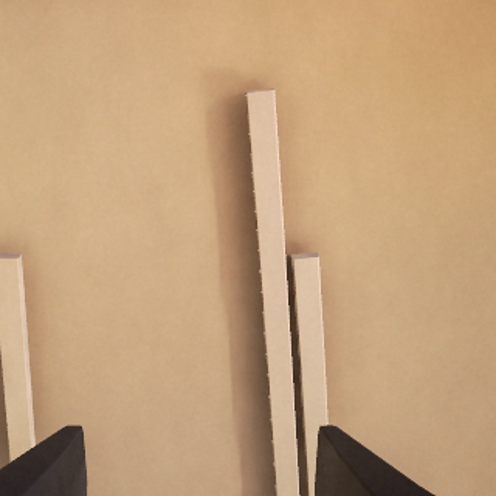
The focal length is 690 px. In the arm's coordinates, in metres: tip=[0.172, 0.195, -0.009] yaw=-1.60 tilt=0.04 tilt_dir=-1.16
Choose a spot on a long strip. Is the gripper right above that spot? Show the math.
Long strip: pixel (258, 99)
Going straight down, the gripper lands at: (196, 323)
Offset right in the picture ~ 0.013 m
Offset up in the picture ~ 0.053 m
Picture right, in the arm's axes = (cos(yaw), sin(yaw)) = (cos(-1.60), sin(-1.60)) = (-0.029, -1.000)
Picture up, in the arm's axes = (-sin(yaw), cos(yaw)) = (1.000, -0.029)
Move = offset right * picture right + offset up * picture up = 0.013 * (-0.029, -1.000) + 0.053 * (1.000, -0.029) = (0.053, -0.015) m
Target = tip + move = (0.172, 0.195) + (0.053, -0.015) = (0.225, 0.180) m
Distance to move = sqrt(0.053**2 + (-0.015)**2) = 0.055 m
Lined up (within 0.02 m)? 0.055 >= 0.02, so no
